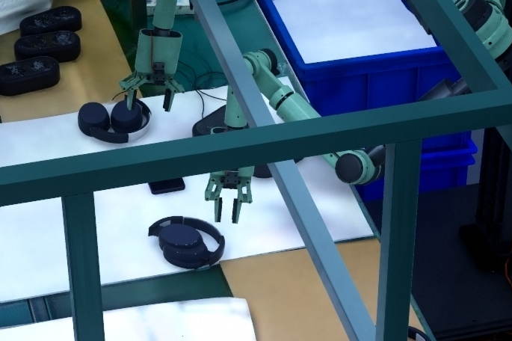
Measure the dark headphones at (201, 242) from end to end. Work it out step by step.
Physical size ≈ 14.2 cm
Edge pixels: (159, 242), (224, 242)
Apparent size = 224 − 159 = 65 px
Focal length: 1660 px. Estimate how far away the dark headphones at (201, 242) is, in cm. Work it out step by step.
Distance from the camera = focal length × physical size ÷ apparent size = 1660 × 14.2 ÷ 65 = 362.6 cm
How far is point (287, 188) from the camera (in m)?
2.946
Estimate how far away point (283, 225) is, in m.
3.702
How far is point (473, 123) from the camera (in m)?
2.279
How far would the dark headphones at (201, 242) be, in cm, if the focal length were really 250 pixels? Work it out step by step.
Distance from the camera = focal length × physical size ÷ apparent size = 250 × 14.2 ÷ 65 = 54.6 cm
